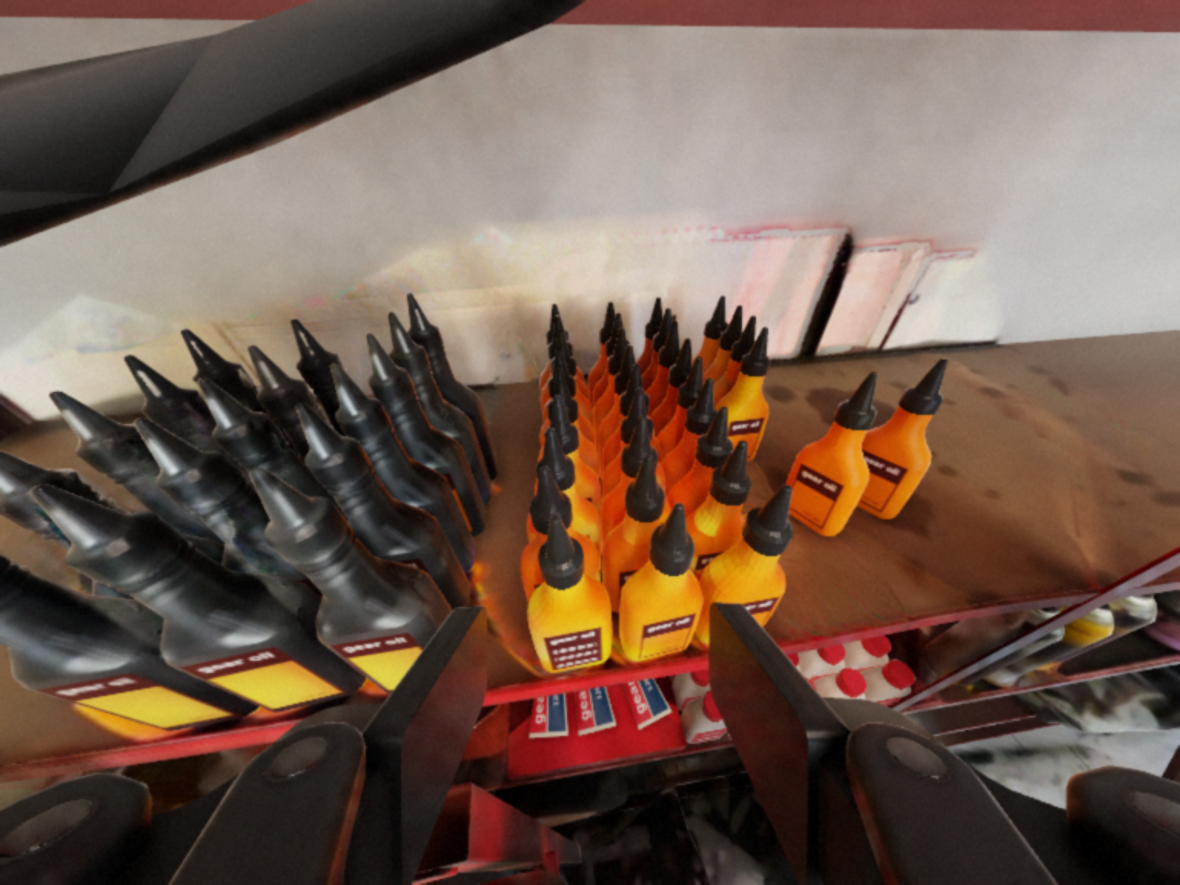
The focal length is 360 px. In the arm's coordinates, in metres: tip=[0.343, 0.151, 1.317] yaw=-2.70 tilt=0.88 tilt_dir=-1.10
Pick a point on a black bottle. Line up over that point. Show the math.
Black bottle: pixel (411, 609)
Going straight down, the gripper lands at: (608, 841)
Gap right in the image: about -0.102 m
Gap up in the image: about 0.054 m
Image right, in the arm's axes = (cos(yaw), sin(yaw)) = (cos(-2.70), sin(-2.70)) = (-0.904, -0.427)
Image up, in the arm's axes = (-sin(yaw), cos(yaw)) = (0.427, -0.904)
Move = gap right * image right + gap up * image up = -0.102 * (-0.904, -0.427) + 0.054 * (0.427, -0.904) = (0.115, -0.005) m
Goal = tip + move = (0.343, 0.151) + (0.115, -0.005) = (0.458, 0.146) m
Distance to move = sqrt(0.115^2 + (-0.005)^2) = 0.115 m
Already lined up (within 0.02 m)? 0.115 >= 0.02, so no
